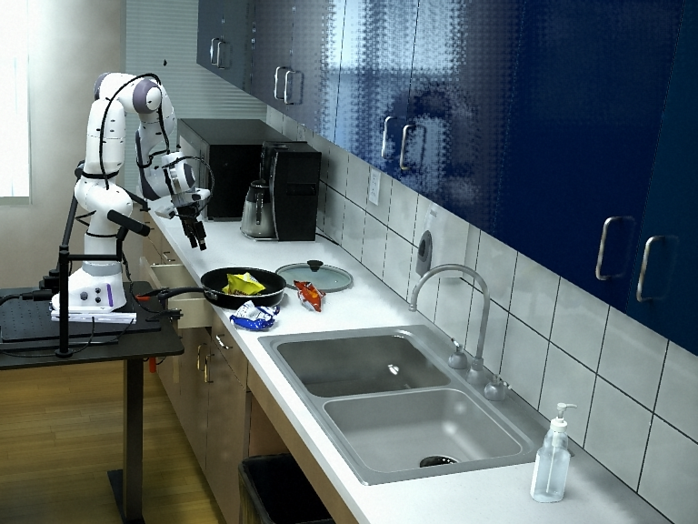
How far from the camera would you say the black coffee maker at x=294, y=172 is? I need it in m. A rough figure will do. around 3.6 m
How far does the cupboard door at x=558, y=219 sit from the low door at x=222, y=466? I need it in m. A rough figure will do. around 1.8 m
Give the 3D distance separating pixel x=264, y=173 and pixel x=50, y=517. I need it in m. A rough figure will do. around 1.5 m
In this image, which is closer: the cupboard door at x=558, y=219 or the low door at x=222, y=466? the cupboard door
How far is it from pixel x=309, y=100 over to the black coffee maker at x=294, y=172? I need it in m. A rough figure will do. around 0.7 m
Checking: how far is pixel x=107, y=92 from my camera right now? I need it in m. A rough figure will do. around 2.8 m
Depth estimate for pixel x=264, y=173, please. I need it in m. A rough figure will do. around 3.6 m
